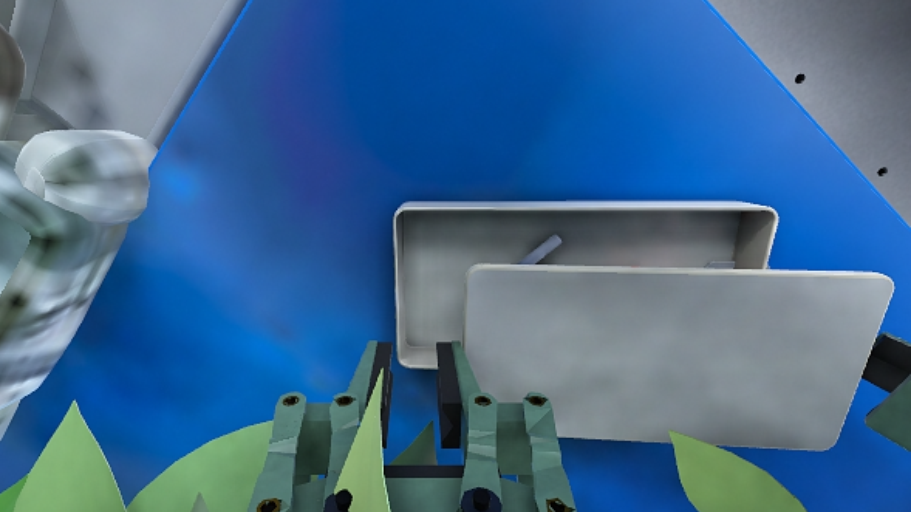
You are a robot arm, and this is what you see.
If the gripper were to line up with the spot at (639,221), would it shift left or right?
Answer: Right.
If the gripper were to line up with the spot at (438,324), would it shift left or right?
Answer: Right.
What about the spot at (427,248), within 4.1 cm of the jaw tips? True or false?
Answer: False.
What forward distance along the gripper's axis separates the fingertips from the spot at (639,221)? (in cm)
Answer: About 2.9 cm.
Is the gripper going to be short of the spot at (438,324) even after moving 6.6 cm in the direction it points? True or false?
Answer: False.
